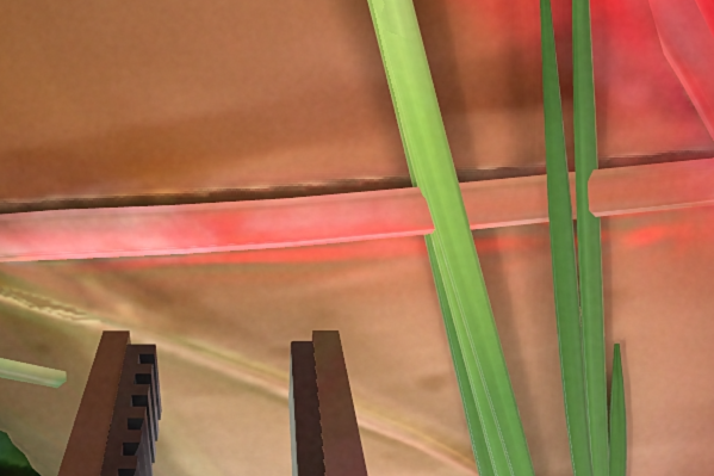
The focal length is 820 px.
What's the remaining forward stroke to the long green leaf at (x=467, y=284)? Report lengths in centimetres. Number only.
4.5
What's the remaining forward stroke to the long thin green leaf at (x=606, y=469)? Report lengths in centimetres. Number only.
6.6
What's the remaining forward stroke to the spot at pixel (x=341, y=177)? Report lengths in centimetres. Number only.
4.3
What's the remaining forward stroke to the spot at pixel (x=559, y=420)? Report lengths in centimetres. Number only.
6.3
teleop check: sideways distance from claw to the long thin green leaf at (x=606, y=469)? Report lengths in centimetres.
9.9 to the right
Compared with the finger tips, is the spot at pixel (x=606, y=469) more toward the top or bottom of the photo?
bottom
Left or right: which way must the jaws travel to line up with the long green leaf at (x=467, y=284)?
right
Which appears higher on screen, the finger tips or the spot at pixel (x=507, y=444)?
the finger tips
